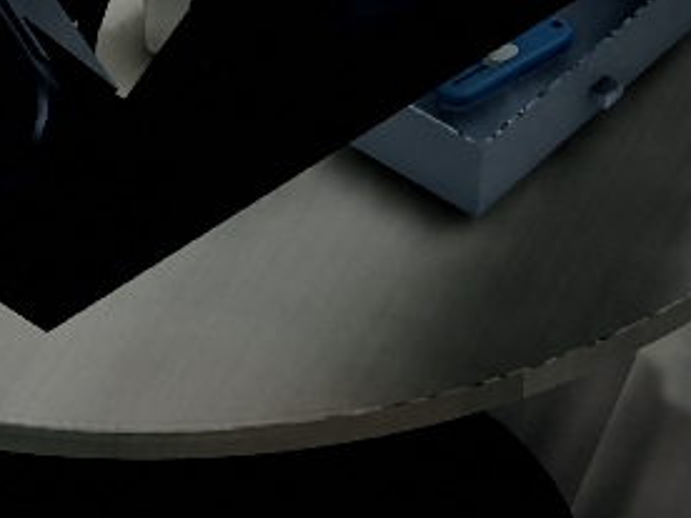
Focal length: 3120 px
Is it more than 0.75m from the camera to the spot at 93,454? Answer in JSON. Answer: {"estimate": true}
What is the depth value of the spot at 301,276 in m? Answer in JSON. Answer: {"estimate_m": 1.82}
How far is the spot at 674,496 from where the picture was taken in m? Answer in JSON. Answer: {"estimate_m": 2.67}
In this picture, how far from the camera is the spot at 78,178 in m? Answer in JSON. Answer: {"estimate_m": 1.31}
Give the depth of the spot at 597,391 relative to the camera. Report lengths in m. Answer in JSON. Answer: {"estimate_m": 2.77}
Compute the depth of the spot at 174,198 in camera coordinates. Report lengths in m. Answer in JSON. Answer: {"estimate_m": 1.32}
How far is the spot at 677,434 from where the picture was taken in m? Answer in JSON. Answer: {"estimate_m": 2.73}
